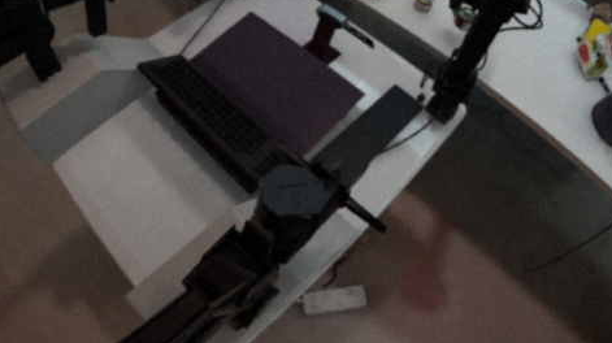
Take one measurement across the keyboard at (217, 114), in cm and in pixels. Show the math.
Real size ~ 11.0 cm
Endpoints: (193, 139), (232, 100)
Size in pixels = sqrt((232 - 193)**2 + (139 - 100)**2) = 55 px
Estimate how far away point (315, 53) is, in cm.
93.9
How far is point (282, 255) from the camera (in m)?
0.407
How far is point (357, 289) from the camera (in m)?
1.349
